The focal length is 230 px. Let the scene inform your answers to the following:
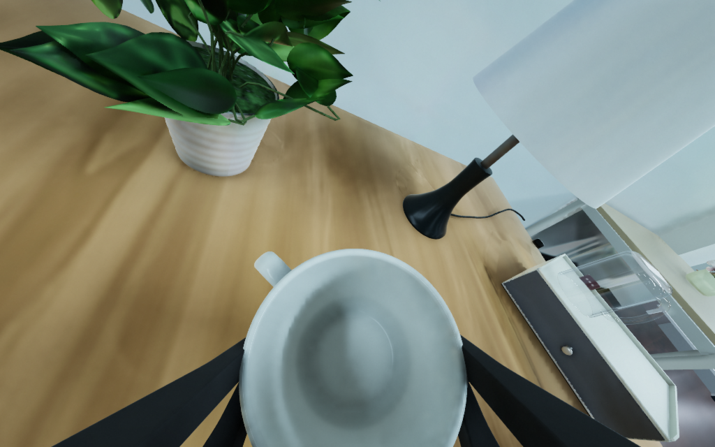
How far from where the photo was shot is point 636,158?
198 mm

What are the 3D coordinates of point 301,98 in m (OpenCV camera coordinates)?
(-0.051, -0.114, 0.210)

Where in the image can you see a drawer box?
[621, 375]

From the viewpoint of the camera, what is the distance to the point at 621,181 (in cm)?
21.5

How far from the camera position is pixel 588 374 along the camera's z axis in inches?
13.21

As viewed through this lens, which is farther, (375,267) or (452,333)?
(375,267)

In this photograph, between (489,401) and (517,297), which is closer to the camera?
(489,401)

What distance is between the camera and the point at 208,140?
0.22 metres

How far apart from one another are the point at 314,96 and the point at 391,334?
20.4cm

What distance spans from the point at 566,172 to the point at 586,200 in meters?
0.04

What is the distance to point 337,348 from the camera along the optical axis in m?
0.15

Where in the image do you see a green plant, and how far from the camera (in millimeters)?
(167, 77), 147 millimeters

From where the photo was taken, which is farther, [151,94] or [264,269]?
[151,94]

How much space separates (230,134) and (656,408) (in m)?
0.62

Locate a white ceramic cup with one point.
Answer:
[357, 339]

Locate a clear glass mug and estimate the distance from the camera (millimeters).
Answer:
(614,284), 323 millimeters

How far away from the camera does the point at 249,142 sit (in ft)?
0.79

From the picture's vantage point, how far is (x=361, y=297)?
0.492 feet

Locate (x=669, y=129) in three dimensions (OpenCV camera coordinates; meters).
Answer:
(0.247, -0.074, 0.182)

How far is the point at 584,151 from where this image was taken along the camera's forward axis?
19.9cm

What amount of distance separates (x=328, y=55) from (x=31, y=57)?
182 millimetres
